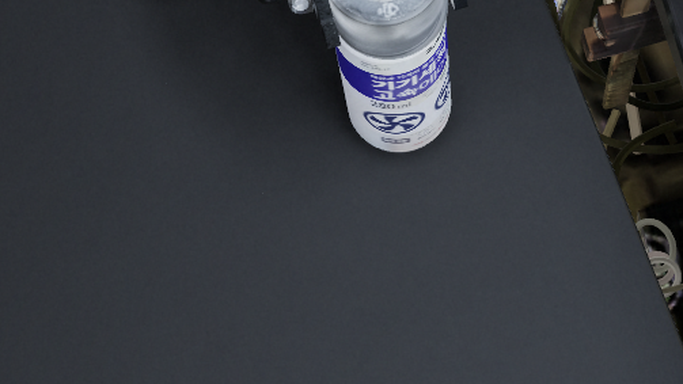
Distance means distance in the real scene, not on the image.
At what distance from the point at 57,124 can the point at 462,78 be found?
0.790ft

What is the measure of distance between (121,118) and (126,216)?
6.0cm

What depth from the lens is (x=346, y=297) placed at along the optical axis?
1.268 m

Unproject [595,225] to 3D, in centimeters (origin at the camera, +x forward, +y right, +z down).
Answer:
(127.0, 14.5, 1.9)

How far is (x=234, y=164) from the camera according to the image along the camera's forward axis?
129.4cm

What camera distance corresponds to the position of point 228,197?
1.289m

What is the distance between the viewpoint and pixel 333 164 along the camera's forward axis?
1.290 meters

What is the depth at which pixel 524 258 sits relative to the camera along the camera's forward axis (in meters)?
1.267

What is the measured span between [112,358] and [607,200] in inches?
11.74

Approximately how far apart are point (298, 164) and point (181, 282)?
0.097 m

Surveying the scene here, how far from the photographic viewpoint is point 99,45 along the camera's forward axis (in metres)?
1.321

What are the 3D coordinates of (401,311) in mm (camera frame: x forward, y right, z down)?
(1263, 34, 68)

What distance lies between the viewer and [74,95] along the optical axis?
1.313 meters

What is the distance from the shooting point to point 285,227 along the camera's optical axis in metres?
1.282

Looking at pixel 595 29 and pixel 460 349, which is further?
pixel 595 29

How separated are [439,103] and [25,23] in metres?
0.266

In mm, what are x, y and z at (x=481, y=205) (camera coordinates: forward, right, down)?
(1278, 81, 8)

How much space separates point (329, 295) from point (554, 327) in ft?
0.425

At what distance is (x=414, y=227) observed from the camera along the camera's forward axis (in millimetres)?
1277
